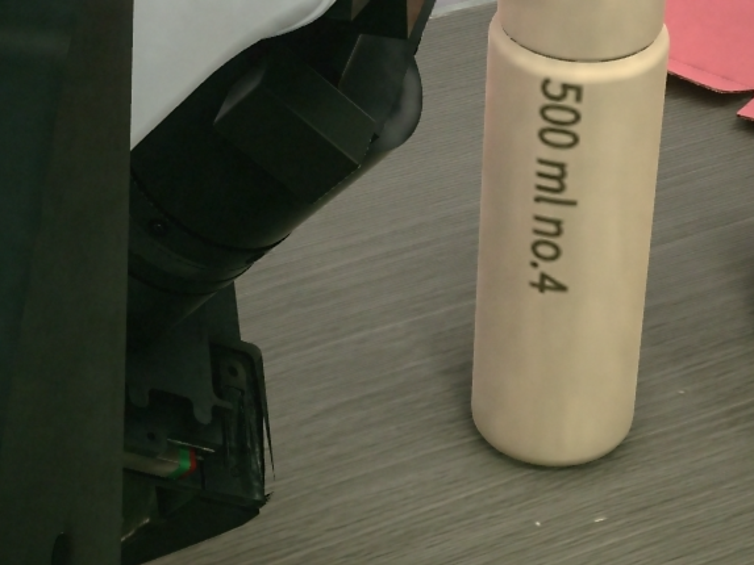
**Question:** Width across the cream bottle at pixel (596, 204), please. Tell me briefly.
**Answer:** I'd estimate 0.058 m.

